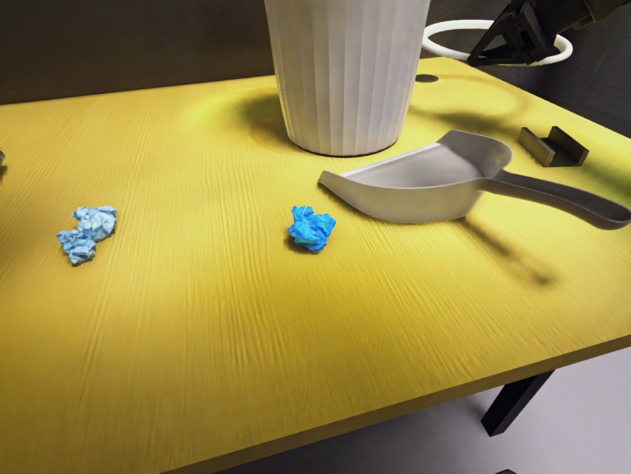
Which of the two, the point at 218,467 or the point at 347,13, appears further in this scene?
the point at 347,13

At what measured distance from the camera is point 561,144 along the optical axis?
49.5 cm

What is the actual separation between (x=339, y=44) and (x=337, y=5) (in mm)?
38

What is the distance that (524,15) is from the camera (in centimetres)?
40.5

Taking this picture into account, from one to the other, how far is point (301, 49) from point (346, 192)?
180 mm

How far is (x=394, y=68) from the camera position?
42.8cm

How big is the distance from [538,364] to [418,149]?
1.109 feet

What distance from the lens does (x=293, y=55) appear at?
0.430 meters

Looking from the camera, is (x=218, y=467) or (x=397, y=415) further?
(x=397, y=415)

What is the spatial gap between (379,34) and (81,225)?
0.383 meters

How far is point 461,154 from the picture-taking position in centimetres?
48.9

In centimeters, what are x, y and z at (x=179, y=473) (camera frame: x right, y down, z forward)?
(-8.6, 14.9, 22.0)

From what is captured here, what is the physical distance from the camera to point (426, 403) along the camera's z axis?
254 mm

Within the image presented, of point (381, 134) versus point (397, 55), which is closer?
point (397, 55)

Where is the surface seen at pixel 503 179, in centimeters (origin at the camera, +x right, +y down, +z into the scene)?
(18.5, -5.6, 34.4)

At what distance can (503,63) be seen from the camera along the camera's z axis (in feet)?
1.589

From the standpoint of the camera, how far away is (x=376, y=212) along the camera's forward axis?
38.7 centimetres
